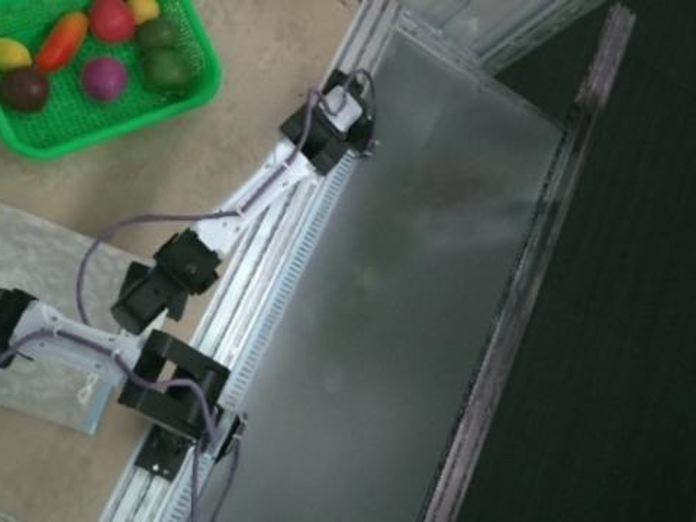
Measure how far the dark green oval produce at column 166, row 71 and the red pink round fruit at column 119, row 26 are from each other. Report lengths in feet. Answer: about 0.3 ft
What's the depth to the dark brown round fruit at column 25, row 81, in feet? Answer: about 3.8 ft
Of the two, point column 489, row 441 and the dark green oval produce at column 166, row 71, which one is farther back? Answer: point column 489, row 441
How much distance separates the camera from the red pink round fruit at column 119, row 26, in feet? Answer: about 4.1 ft
